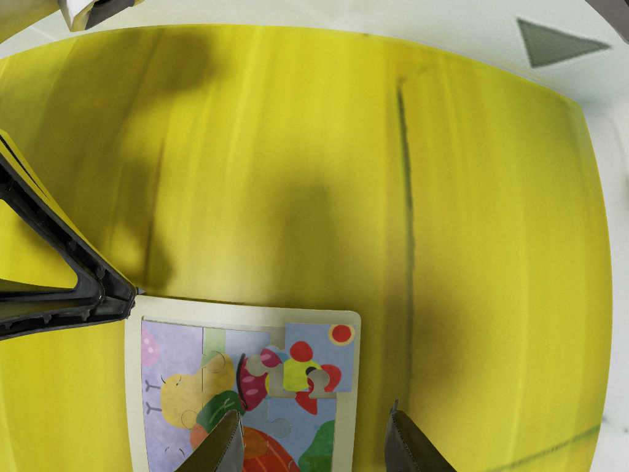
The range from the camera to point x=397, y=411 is 8.6 cm.
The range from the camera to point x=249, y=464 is 12.1 cm.
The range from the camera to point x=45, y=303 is 7.6 cm.
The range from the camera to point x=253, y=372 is 13.2 cm.
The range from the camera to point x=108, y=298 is 9.3 cm.
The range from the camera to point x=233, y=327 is 13.5 cm.
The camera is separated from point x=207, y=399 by 12.5 cm.
